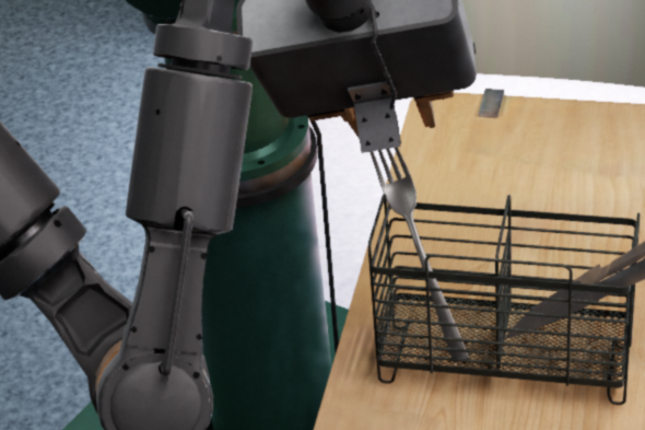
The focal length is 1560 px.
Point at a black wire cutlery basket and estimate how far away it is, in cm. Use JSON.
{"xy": [501, 278], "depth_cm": 114.5}
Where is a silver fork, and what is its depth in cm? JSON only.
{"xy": [395, 192], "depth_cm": 121.7}
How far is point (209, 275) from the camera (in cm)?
143.5
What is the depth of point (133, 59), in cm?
277.2
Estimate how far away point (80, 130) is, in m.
2.610
